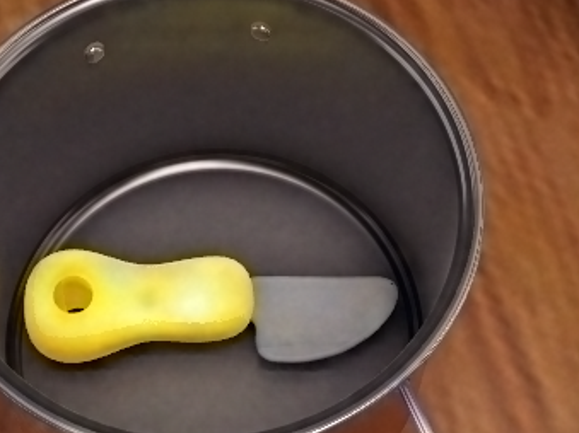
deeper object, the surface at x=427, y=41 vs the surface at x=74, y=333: the surface at x=427, y=41
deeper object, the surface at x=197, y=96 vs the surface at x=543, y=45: the surface at x=543, y=45
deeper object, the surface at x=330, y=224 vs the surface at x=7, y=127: the surface at x=330, y=224
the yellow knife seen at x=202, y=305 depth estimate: 23.6cm
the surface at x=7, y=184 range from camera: 22.6cm
